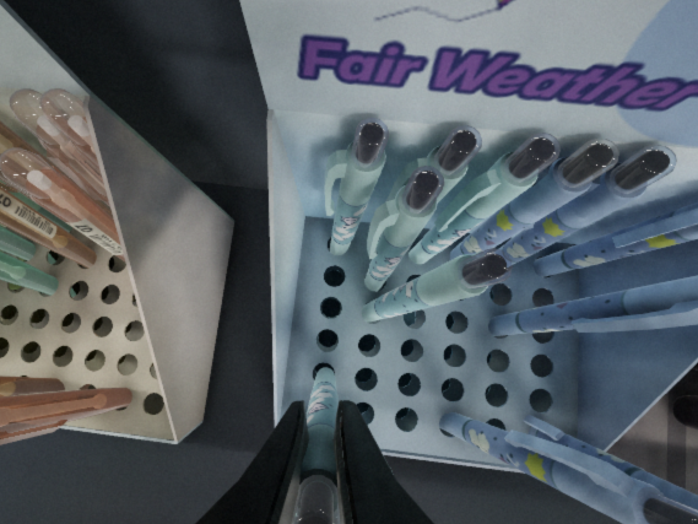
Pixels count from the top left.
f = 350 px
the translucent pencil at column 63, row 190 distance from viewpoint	10 cm
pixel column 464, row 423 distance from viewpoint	16 cm
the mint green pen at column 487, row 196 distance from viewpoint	11 cm
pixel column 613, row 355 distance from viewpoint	17 cm
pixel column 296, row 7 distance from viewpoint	6 cm
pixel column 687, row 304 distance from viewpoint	10 cm
